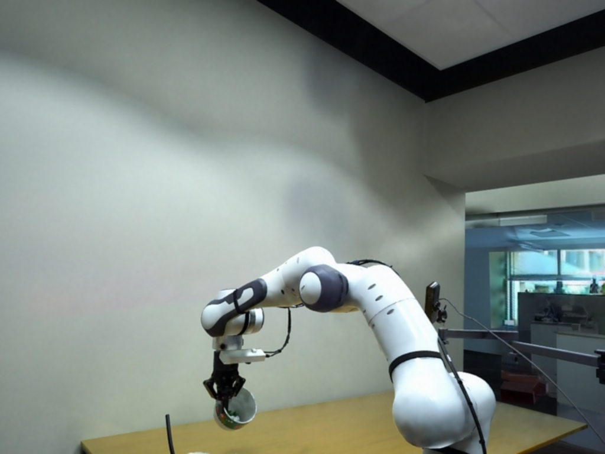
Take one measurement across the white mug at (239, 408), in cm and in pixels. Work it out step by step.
Actual span ≈ 13.3 cm
Edges: (215, 422), (255, 400)
Span in the image = √((255 − 215)² + (422 − 400)²) = 46 px
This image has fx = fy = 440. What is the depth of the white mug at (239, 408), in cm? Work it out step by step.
Depth = focal length × actual span ÷ span in the image = 440 × 13.3 ÷ 46 = 127.2 cm
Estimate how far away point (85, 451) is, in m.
1.496
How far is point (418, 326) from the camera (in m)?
0.817
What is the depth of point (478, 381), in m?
0.813
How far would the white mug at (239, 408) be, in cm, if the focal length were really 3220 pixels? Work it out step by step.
Depth = focal length × actual span ÷ span in the image = 3220 × 13.3 ÷ 46 = 931.0 cm
